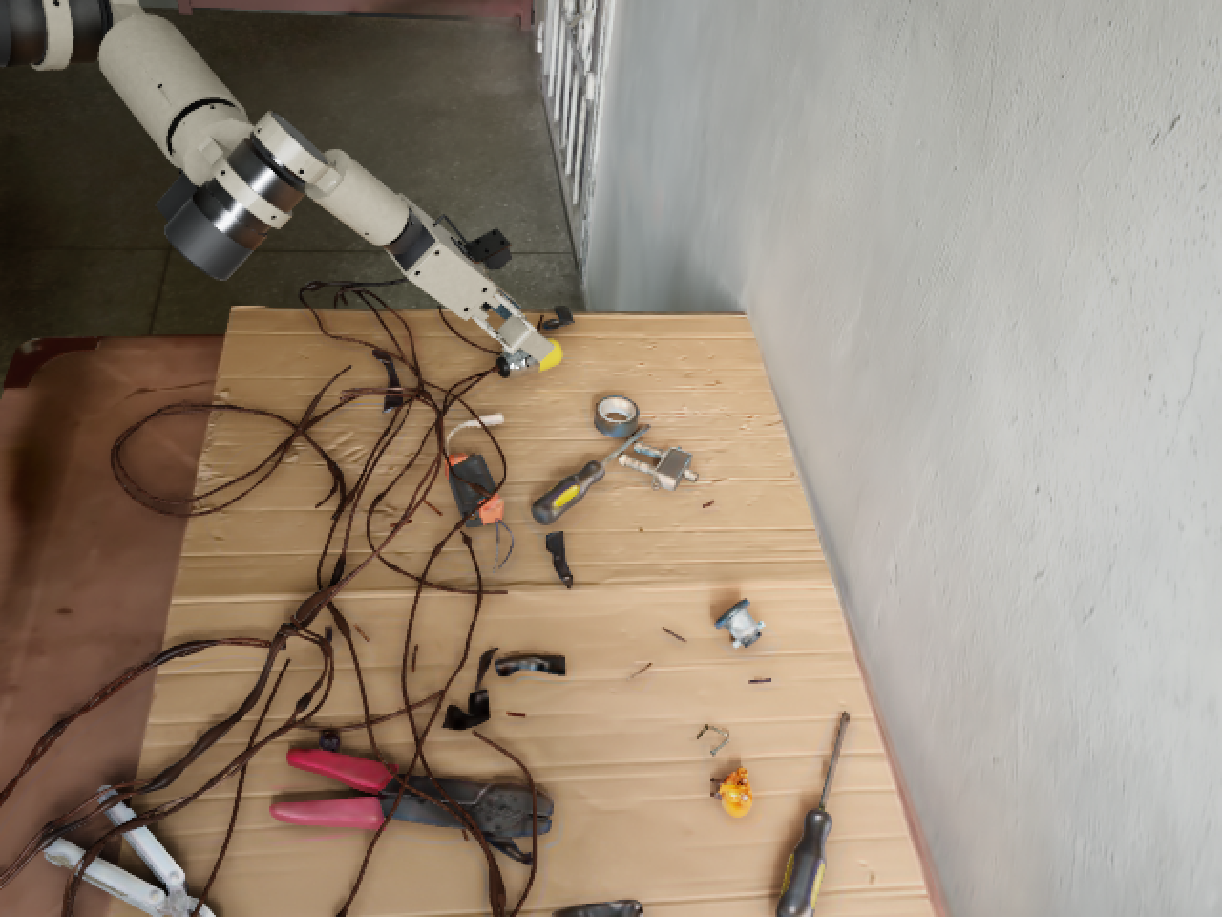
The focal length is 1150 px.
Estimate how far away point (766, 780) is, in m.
0.83
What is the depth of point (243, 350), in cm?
111.0
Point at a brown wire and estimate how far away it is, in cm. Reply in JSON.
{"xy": [337, 574], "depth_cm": 91.3}
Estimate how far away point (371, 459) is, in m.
1.02
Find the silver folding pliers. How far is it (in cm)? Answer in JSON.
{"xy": [138, 896], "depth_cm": 71.3}
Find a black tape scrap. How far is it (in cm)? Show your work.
Location: (558, 669)
Edges: (495, 664), (564, 664)
Size in the image = 564 - 495 = 69 px
Real size ≈ 5.3 cm
Depth = focal length * real size / size in the image = 1150 * 5.3 / 69 = 88.3 cm
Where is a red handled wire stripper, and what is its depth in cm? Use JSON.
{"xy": [308, 810], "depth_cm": 76.8}
